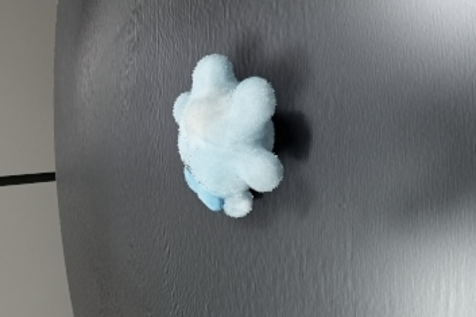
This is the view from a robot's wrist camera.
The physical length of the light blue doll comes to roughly 3.8 inches.
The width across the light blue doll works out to 2.3 inches.
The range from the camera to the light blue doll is 8.2 inches.
